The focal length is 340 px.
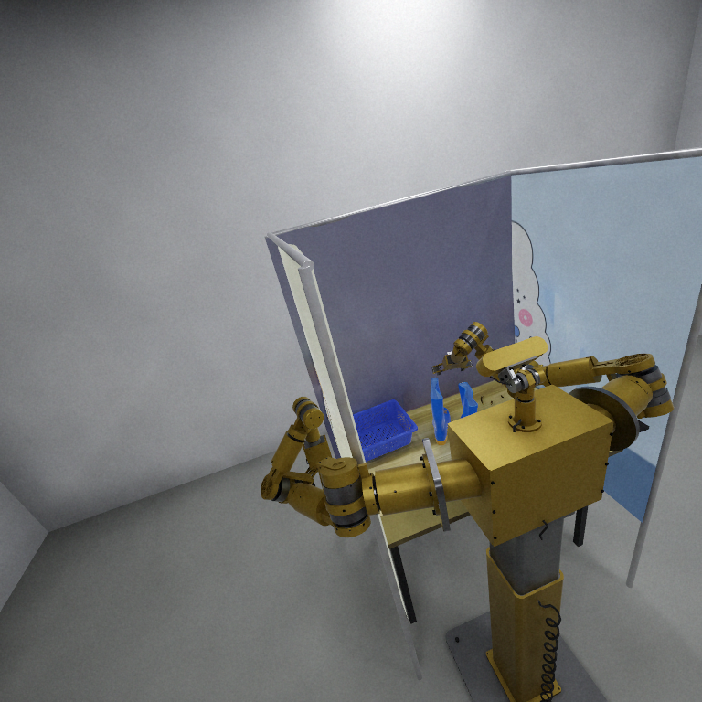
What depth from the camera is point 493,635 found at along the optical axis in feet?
4.24

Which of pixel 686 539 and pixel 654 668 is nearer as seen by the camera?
pixel 654 668

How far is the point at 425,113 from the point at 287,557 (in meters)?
2.87

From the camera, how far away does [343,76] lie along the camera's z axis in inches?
78.61

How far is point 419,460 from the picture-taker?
4.856ft

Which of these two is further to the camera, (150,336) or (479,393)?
(150,336)

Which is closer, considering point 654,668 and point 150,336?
point 654,668

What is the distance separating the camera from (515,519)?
0.79 meters

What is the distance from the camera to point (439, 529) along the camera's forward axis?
6.438ft

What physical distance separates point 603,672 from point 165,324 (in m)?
2.78

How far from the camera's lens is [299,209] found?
2.21m

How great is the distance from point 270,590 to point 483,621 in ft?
3.59

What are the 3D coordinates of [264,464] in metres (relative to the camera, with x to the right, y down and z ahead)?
(-0.697, 0.919, 2.760)

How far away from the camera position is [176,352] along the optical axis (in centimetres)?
235.5

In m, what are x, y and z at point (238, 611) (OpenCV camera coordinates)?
(-0.598, 1.376, 1.810)

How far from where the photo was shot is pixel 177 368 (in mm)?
2401

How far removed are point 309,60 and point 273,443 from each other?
2613 millimetres
